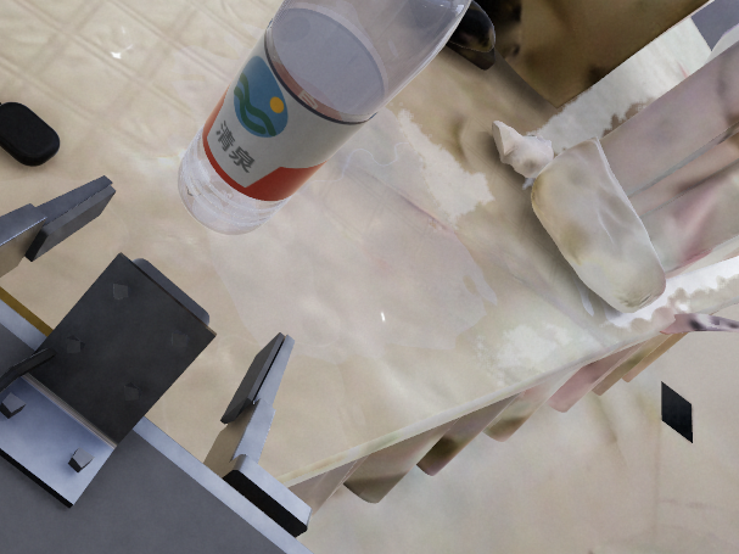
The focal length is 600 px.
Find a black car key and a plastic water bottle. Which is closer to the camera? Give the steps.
Black car key: pixel (3, 126), depth ≈ 30.2 cm
Plastic water bottle: pixel (368, 44), depth ≈ 21.8 cm
Depths: 21.8 < 30.2
Answer: plastic water bottle
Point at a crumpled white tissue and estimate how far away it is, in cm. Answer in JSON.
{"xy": [530, 151], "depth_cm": 50.9}
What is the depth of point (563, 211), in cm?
46.7
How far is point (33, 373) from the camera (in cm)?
13.0
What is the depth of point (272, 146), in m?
0.274
